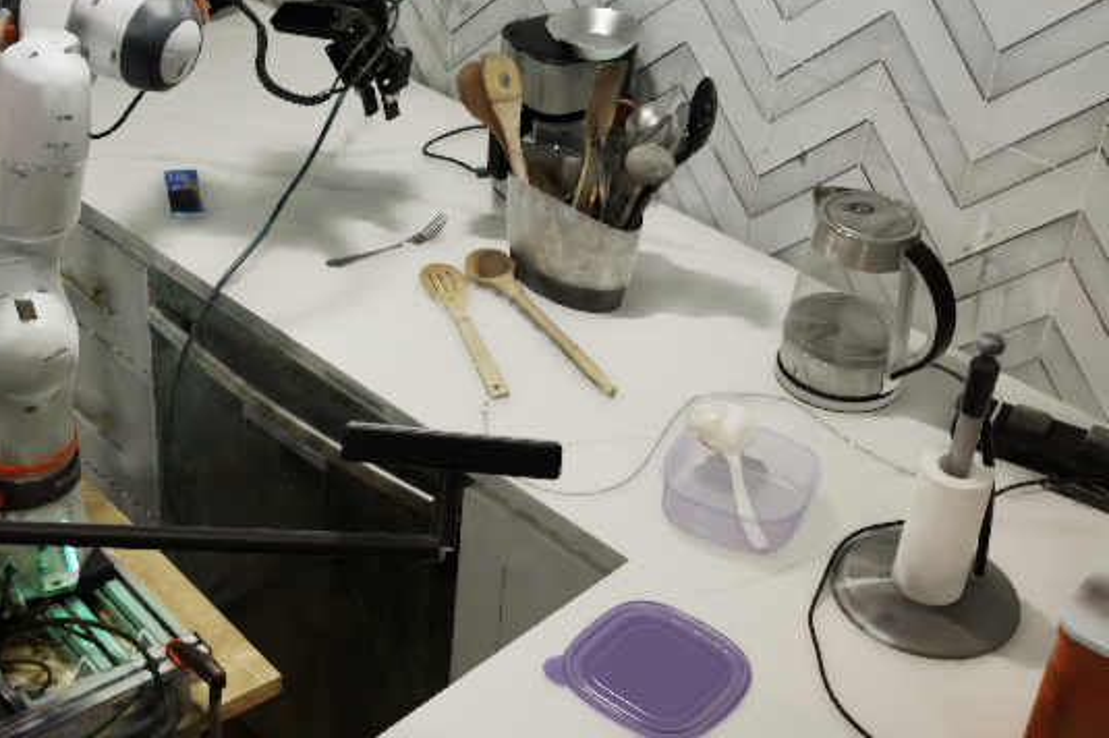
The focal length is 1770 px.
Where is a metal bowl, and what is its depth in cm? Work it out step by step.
Pixel: (569, 25)
Endpoints: (551, 33), (644, 33)
Span in the image = 644 - 551 = 93 px
Physical span ≈ 12.5 cm
Depth = focal length × physical span / span in the image = 1770 × 12.5 / 93 = 237.9 cm
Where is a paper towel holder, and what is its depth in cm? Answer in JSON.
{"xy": [923, 616], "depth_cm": 183.8}
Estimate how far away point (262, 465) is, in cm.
242.8
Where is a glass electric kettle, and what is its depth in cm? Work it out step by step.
Pixel: (884, 249)
Endpoints: (853, 398), (897, 198)
Span in the image = √((897 - 853)² + (398 - 198)²) = 205 px
Physical span ≈ 24.6 cm
Depth = focal length × physical span / span in the image = 1770 × 24.6 / 205 = 212.4 cm
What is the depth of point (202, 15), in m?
1.831
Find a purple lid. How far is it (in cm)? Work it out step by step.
Pixel: (664, 668)
Endpoints: (589, 625), (725, 717)
Span in the image = √((725 - 589)² + (717 - 625)²) = 164 px
Physical span ≈ 17.0 cm
Depth = focal length × physical span / span in the image = 1770 × 17.0 / 164 = 183.5 cm
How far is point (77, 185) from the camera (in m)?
1.816
